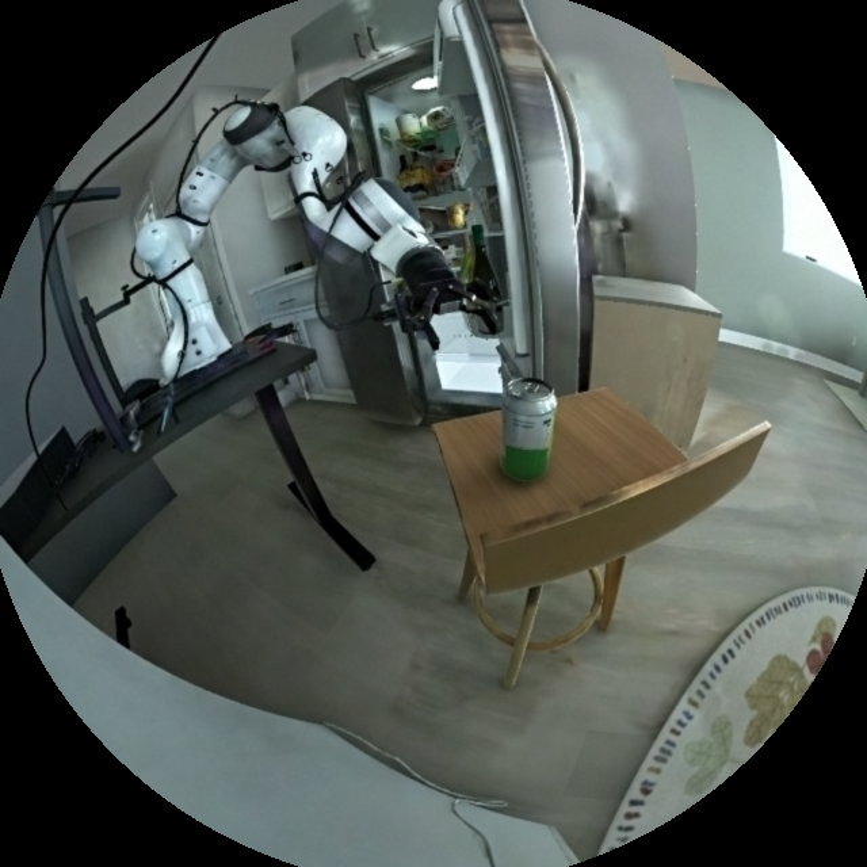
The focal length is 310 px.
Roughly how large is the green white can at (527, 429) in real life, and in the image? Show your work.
Actual size ≈ 12.8 cm
Edge pixels: (527, 480), (529, 378)
Size in the image = √((529 − 527)² + (480 − 378)²) = 102 px
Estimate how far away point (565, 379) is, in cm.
72.8
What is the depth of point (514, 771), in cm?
39.2
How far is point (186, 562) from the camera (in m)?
1.033
